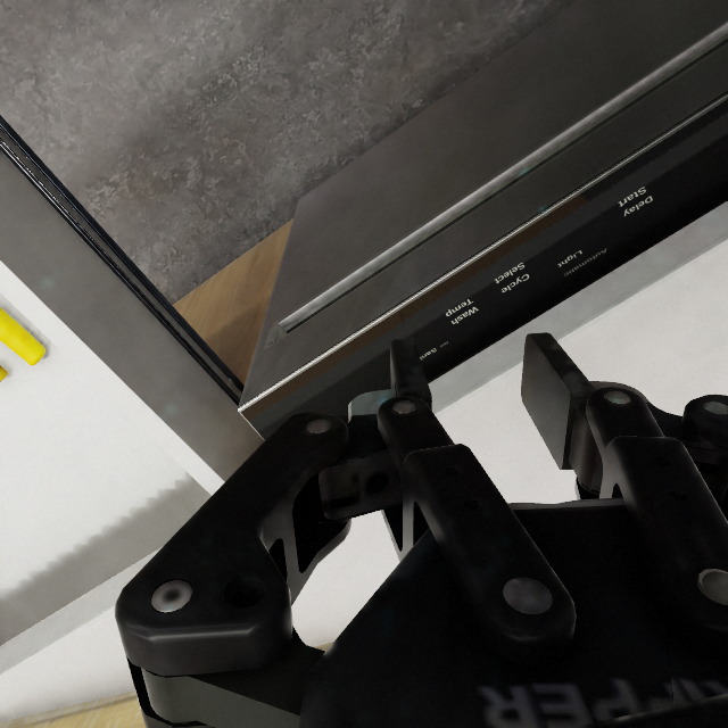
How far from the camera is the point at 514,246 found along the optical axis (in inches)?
12.05

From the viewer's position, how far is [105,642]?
32.1 cm

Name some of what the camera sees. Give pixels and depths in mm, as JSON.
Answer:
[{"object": "yellow toy fry", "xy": [25, 345], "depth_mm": 405}]

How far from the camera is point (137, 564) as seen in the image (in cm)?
33.2

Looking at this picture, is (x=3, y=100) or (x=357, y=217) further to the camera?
(x=3, y=100)

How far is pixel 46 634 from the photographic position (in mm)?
332

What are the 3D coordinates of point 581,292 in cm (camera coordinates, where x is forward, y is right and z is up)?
(27.7, 9.9, 3.2)

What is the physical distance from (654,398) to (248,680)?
24.4 cm

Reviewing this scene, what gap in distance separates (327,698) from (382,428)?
0.196 feet

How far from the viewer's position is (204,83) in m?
0.990

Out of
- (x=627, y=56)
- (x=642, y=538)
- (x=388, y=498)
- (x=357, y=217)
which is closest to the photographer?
(x=642, y=538)

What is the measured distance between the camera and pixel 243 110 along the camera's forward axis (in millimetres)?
1012

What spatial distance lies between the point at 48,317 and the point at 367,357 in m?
0.165

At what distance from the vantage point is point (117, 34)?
0.953 m

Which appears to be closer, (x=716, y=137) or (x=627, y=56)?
(x=716, y=137)

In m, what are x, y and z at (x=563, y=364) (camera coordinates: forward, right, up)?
(0.151, 0.049, 0.000)

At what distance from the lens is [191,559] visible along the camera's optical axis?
0.296 ft

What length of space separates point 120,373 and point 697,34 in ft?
1.332
